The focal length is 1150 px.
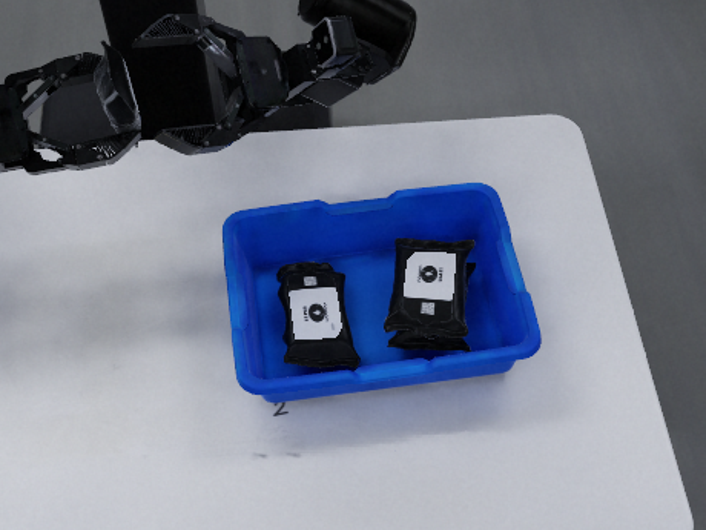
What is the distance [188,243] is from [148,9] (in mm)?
545

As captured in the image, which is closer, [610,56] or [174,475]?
[174,475]

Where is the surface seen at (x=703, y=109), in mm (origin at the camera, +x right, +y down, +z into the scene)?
(763, -338, 2523)

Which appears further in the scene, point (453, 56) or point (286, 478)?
point (453, 56)

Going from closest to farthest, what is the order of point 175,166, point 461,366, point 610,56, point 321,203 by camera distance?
1. point 461,366
2. point 321,203
3. point 175,166
4. point 610,56

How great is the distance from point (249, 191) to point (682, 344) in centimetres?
107.7

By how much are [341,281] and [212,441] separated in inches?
9.12

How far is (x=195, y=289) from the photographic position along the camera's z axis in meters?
1.34

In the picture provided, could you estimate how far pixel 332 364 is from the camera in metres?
1.25

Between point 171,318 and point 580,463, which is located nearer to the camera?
point 580,463

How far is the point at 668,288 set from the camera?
7.361ft

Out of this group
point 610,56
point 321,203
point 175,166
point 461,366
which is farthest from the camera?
point 610,56

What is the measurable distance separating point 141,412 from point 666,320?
1266mm

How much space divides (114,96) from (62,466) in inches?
15.53

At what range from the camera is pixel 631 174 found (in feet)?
7.93

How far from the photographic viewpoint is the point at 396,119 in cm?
252.8

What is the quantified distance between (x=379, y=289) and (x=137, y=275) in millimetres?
288

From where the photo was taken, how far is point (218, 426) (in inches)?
48.35

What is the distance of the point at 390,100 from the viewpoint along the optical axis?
2.56m

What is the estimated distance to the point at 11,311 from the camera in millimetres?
1322

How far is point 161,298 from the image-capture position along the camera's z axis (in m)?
1.33

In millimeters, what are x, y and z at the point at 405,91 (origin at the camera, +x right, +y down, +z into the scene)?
(119, -390, 2578)

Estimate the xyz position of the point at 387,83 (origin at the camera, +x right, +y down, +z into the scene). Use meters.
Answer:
(0.078, -0.410, 2.594)
